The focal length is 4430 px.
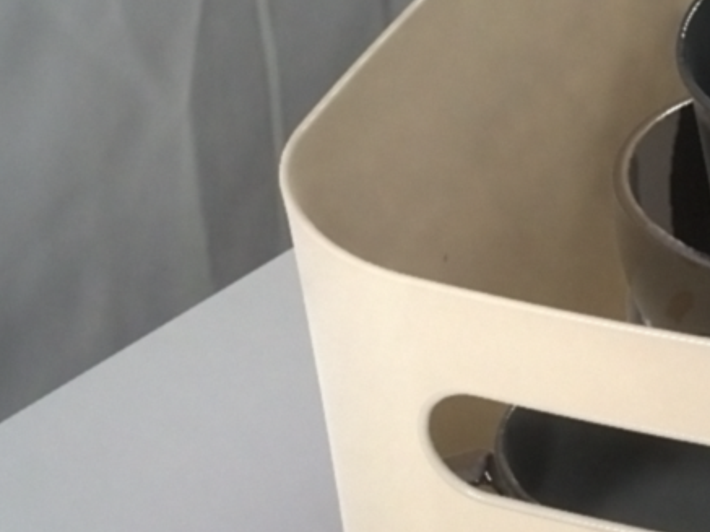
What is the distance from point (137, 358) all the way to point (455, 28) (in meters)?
0.180

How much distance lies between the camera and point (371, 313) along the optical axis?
87.1 cm

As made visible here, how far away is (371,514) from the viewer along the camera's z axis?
908 millimetres

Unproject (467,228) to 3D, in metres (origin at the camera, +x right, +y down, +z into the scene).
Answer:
(0.025, -0.008, 0.989)

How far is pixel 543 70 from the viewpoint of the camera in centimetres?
101.5

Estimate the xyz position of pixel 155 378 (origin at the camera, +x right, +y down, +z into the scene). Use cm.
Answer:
(-5.0, 2.8, 111.1)

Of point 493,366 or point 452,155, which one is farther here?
point 452,155

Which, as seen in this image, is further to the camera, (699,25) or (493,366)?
(699,25)

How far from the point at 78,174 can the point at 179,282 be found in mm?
61

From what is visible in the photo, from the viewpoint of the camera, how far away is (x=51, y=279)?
1.200 meters

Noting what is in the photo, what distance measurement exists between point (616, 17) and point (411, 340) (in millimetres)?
197

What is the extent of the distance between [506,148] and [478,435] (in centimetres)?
6.5

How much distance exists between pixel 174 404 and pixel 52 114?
0.116 m

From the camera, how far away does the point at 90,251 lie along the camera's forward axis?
1.209 meters

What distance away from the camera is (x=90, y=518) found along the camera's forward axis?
105.8 cm

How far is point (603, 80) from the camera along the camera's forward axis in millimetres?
1043

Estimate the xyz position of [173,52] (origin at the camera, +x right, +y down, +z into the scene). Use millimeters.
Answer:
(-50, -58, 1211)

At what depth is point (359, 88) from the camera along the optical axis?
0.936m

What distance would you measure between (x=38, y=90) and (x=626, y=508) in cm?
26.9

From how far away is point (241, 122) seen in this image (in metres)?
1.244
